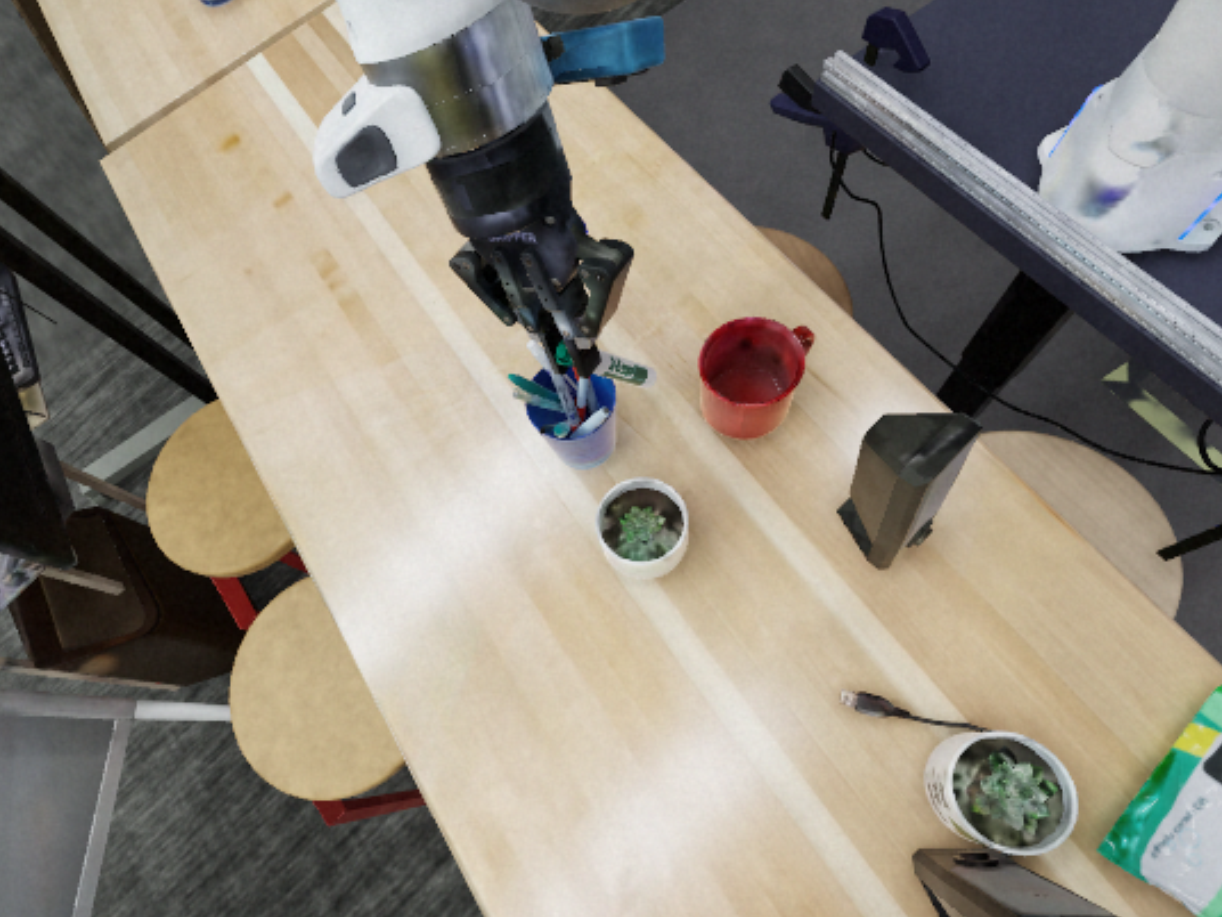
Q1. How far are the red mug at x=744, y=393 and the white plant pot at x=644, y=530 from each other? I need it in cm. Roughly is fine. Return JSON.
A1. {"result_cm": 18}

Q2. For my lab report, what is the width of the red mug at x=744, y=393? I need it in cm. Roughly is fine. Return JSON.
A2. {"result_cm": 8}

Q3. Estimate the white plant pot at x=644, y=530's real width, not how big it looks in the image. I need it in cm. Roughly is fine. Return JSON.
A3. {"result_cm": 8}

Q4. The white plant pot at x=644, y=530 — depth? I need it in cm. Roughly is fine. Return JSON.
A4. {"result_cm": 60}

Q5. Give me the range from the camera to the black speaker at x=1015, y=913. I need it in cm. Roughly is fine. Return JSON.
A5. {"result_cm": 37}

